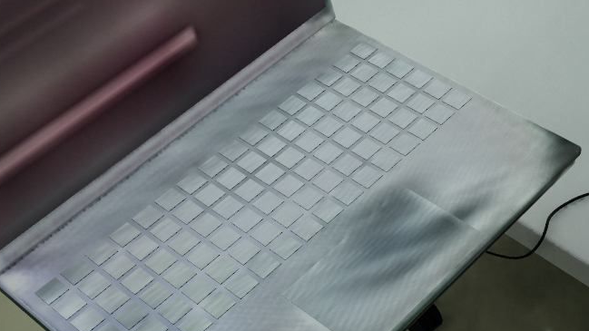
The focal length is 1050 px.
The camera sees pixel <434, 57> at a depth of 41 inches.
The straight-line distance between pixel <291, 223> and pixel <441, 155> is 4 inches.
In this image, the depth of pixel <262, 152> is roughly 27 inches.
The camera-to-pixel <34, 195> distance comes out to 24 inches.
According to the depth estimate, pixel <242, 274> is 24 inches from the camera.
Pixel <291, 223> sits 25 inches from the camera.
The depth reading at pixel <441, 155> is 26 inches.
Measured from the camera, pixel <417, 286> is 24 inches away.
